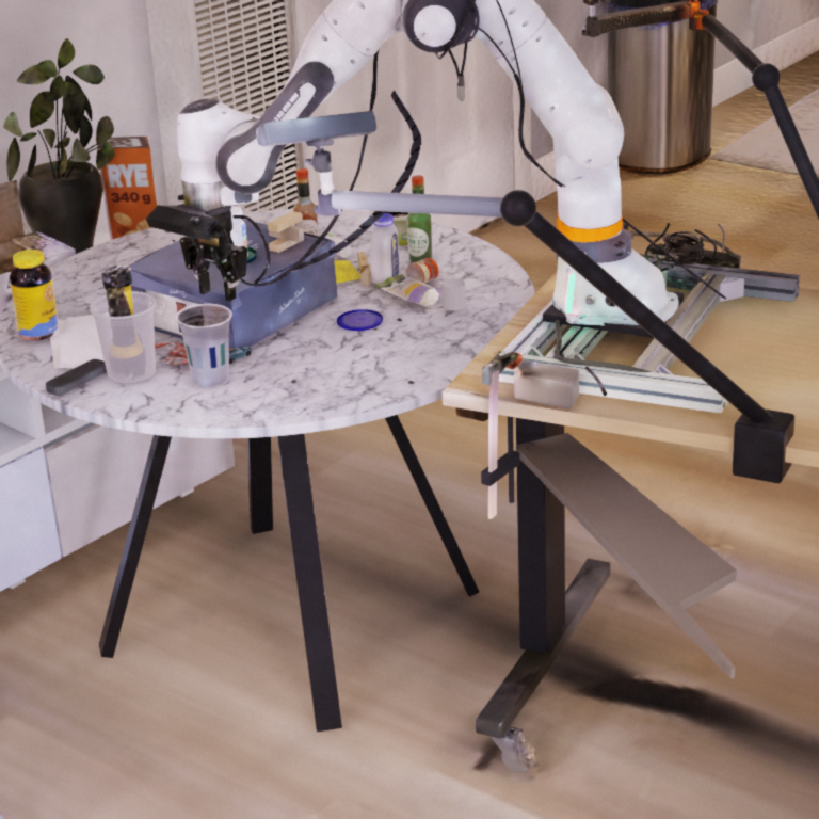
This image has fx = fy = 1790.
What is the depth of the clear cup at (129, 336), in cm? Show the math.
Real size ≈ 9.8 cm
Opposite edges: (99, 336), (154, 336)
Size in pixels = 154 - 99 = 55 px
Depth = focal length * real size / size in pixels = 1790 * 9.8 / 55 = 318.9 cm
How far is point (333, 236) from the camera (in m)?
3.73
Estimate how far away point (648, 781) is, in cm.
332.4
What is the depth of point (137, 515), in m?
3.63
